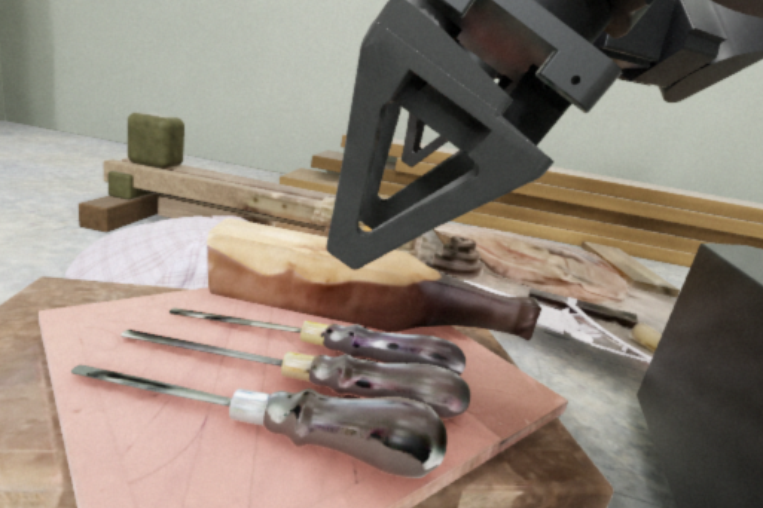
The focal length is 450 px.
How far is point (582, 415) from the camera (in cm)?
59.1
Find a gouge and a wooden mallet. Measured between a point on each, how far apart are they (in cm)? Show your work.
Gouge: at (421, 388), depth ≈ 29.0 cm
Wooden mallet: at (399, 277), depth ≈ 38.6 cm
Difference in the image plane ≈ 6.7 cm
Depth difference = 38.6 − 29.0 = 9.6 cm
Total distance = √(difference in the image plane² + depth difference²) = √(6.7² + 9.6²) = 11.7 cm
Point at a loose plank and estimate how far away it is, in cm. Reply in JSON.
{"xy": [647, 279], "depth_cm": 117.1}
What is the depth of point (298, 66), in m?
1.774
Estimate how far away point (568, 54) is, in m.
0.123
